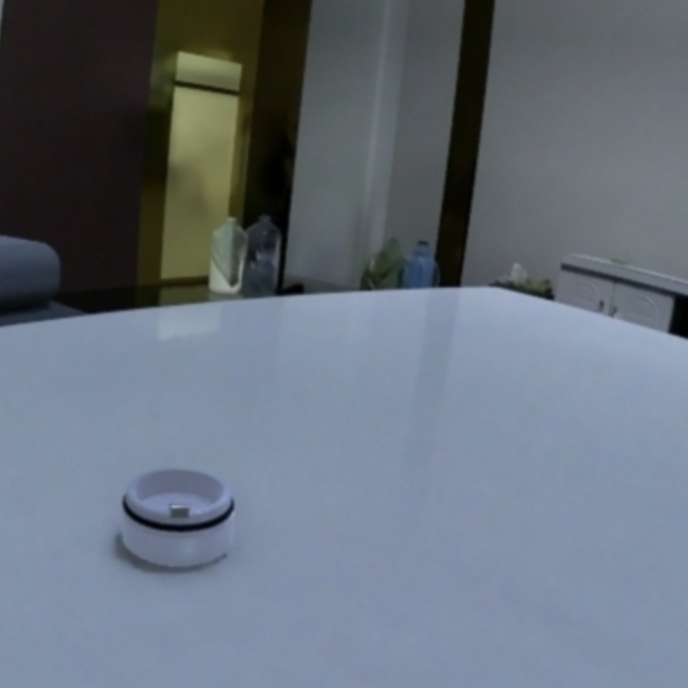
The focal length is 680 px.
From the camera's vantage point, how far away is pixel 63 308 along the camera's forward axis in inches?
48.77

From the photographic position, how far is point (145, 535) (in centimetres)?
14.1

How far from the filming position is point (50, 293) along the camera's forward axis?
1204 mm

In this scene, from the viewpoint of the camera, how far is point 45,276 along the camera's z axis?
1.180 metres

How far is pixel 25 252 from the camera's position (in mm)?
1151

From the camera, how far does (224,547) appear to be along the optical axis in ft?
0.490
